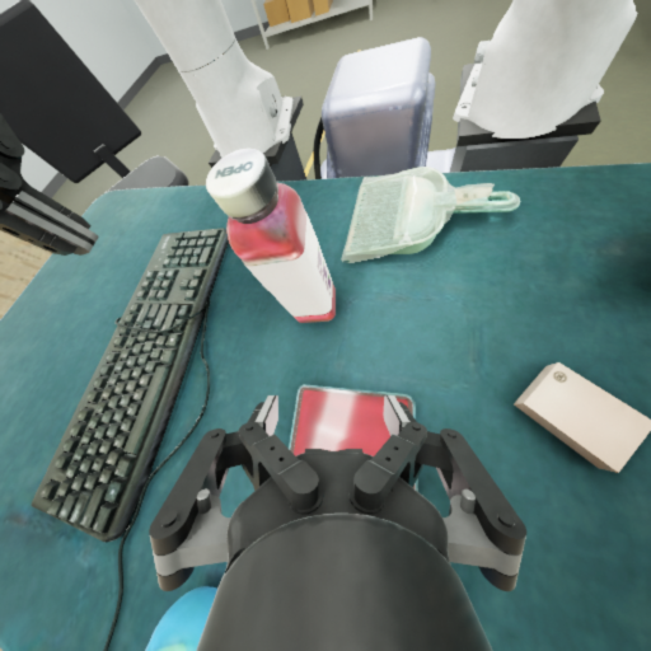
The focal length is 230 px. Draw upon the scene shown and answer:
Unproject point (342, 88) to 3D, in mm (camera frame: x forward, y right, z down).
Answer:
(457, 35, -480)

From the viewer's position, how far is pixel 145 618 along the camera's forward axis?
0.747 ft

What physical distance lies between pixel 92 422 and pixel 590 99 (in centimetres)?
82.3

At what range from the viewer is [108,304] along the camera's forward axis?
16.68 inches

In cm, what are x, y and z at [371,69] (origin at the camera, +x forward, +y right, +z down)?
(45.8, 9.4, -52.0)

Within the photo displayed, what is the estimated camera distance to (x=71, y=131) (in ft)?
3.45

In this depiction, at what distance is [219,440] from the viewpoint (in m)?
0.12

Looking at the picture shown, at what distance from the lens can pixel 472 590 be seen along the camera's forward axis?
0.18 meters

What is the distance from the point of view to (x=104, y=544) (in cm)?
26.3

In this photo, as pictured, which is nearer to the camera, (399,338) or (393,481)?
(393,481)

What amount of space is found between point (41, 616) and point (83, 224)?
0.43 metres

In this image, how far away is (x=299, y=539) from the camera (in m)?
0.06

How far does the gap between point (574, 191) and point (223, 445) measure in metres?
0.48

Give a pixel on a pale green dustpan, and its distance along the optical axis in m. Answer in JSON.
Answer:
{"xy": [402, 215], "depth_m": 0.300}

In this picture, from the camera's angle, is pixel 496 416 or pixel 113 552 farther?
pixel 113 552

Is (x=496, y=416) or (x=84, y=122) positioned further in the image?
(x=84, y=122)

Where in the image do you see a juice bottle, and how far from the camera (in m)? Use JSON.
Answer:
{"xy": [281, 258], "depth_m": 0.180}

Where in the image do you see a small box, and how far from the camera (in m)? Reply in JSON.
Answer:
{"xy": [576, 398], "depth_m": 0.198}

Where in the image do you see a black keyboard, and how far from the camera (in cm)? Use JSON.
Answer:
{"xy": [144, 399], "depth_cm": 30.2}

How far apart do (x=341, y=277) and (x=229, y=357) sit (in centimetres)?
19.5

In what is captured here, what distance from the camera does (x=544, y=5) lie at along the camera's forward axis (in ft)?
0.80
